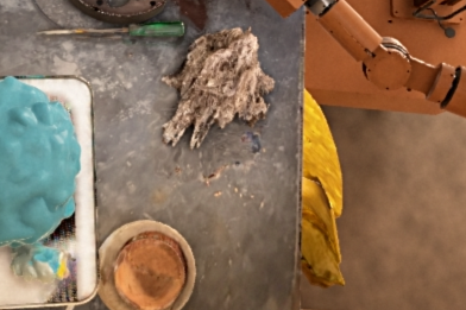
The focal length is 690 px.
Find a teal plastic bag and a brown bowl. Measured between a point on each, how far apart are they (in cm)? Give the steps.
Teal plastic bag: pixel (10, 163), depth ≈ 66.7 cm
Brown bowl: pixel (142, 278), depth ≈ 95.2 cm
Difference across the image ≈ 23.3 cm
Depth difference = 95.2 - 66.7 = 28.5 cm
Distance = √(difference across the image² + depth difference²) = √(23.3² + 28.5²) = 36.8 cm
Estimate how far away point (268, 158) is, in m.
1.128
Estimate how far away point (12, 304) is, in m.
0.715
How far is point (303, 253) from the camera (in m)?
1.323
